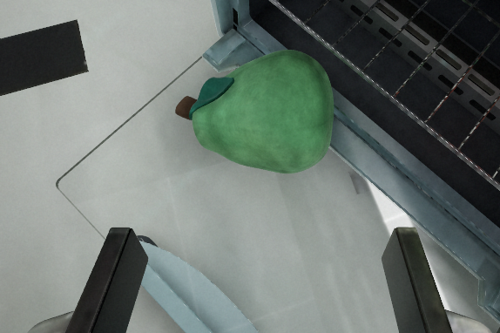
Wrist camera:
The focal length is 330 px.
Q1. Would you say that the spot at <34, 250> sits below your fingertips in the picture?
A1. Yes.

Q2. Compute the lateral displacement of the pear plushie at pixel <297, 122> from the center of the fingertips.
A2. From here, 1.4 centimetres to the right.

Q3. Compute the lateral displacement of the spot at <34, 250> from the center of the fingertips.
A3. From here, 16.0 centimetres to the left.

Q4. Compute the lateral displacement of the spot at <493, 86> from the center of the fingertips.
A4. From here, 14.2 centimetres to the right.

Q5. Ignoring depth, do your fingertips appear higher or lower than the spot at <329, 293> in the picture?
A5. The fingertips are higher in the picture.

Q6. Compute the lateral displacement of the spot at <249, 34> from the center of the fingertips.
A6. From here, 1.5 centimetres to the left.

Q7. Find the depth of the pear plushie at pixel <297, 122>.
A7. That's 15.3 centimetres.

